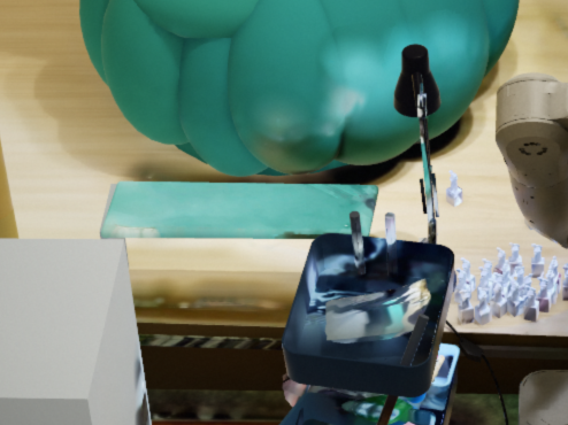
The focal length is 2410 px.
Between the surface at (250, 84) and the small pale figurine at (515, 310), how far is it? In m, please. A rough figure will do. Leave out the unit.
0.7

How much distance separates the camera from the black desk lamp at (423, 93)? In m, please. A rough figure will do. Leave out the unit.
4.3

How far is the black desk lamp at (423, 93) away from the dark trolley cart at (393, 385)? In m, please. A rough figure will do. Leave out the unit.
0.7

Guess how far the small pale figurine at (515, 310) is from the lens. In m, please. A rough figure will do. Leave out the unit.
4.5

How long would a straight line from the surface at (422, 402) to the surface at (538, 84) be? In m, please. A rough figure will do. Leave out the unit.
0.7

